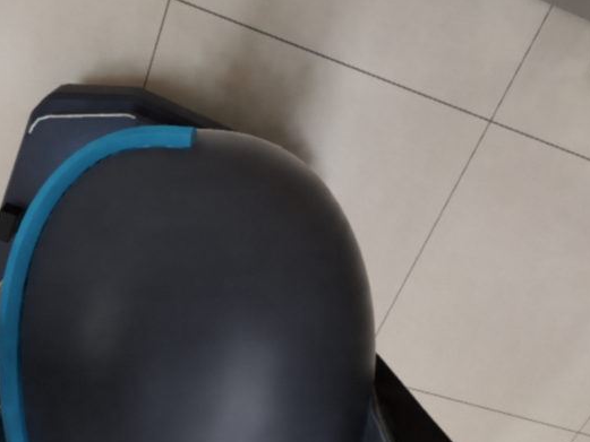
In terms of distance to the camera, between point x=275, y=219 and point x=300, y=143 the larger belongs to point x=300, y=143.
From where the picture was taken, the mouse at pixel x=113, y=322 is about 3 inches away.
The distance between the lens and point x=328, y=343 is 3 inches.
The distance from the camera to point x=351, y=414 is 3 inches.
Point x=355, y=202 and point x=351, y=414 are 41 inches apart.
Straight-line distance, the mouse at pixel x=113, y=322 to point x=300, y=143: 39 inches.
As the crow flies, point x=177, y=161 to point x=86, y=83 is 39 inches.
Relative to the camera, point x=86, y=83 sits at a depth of 38 inches.
